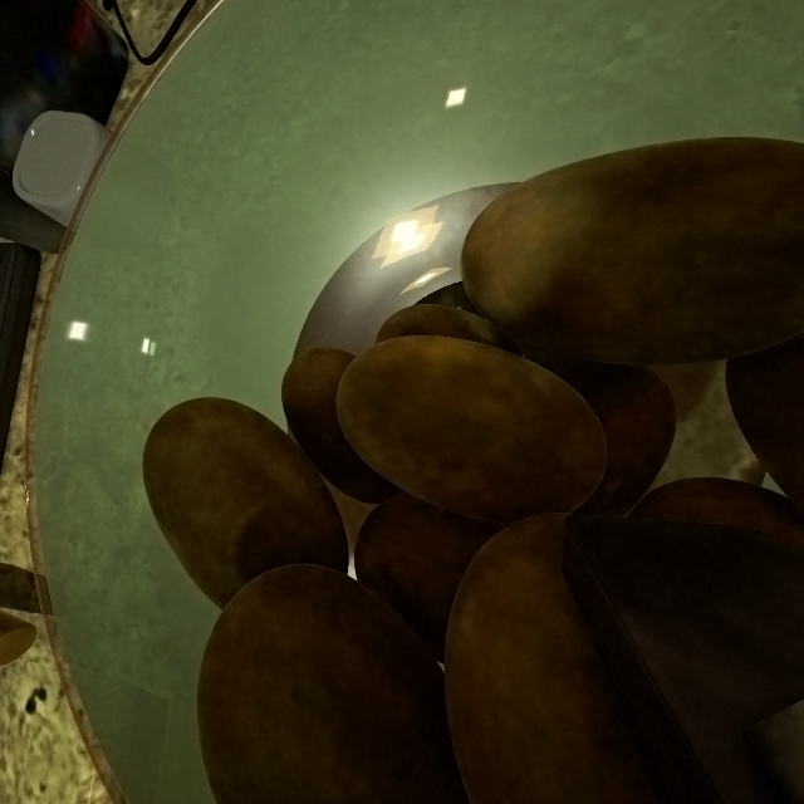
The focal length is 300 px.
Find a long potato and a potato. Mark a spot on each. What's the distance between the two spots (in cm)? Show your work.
Long potato: at (627, 256), depth ~ 6.9 cm
Potato: at (475, 405), depth ~ 7.0 cm
Difference across the image ~ 4.9 cm
Depth difference = 7.0 - 6.9 = 0.1 cm
Distance = sqrt(difference across the image**2 + depth difference**2) = sqrt(4.9**2 + 0.1**2) = 4.9 cm
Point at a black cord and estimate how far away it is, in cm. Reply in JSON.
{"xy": [153, 59], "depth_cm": 24.1}
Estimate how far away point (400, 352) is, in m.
0.082
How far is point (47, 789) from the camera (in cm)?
21.1
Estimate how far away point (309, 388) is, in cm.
11.7
